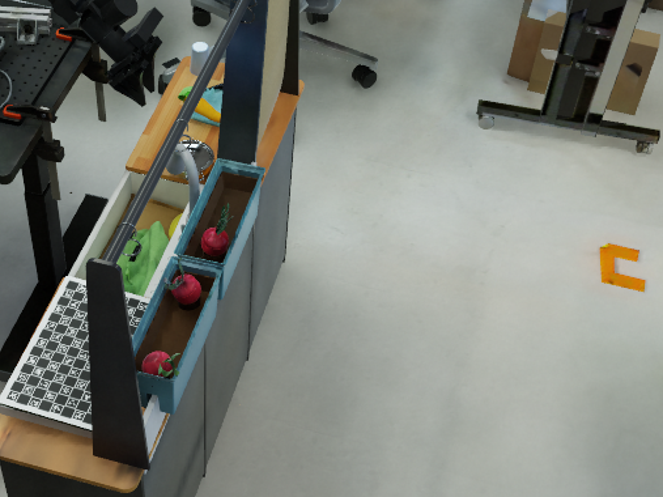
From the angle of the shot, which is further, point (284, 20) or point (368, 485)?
point (368, 485)

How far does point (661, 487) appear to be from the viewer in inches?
106.14

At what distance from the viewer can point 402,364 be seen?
9.419 ft

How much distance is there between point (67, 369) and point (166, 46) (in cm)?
181.5

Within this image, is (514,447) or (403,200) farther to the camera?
(403,200)

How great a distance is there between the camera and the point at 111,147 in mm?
3307

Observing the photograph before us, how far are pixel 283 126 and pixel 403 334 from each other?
0.67 meters

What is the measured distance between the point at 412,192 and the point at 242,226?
3.902 ft

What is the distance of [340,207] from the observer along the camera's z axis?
10.563 ft

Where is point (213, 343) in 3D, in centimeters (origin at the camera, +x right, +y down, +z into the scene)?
(-23.8, 19.1, 234.9)

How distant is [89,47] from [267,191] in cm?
49.2

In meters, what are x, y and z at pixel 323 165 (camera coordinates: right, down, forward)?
(-0.023, -0.237, 3.328)

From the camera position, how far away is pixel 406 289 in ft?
9.96

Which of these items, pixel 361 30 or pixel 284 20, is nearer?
pixel 284 20

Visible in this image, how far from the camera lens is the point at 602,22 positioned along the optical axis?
3.18 meters

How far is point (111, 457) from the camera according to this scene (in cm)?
195.7

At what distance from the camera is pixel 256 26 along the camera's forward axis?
2.10 metres
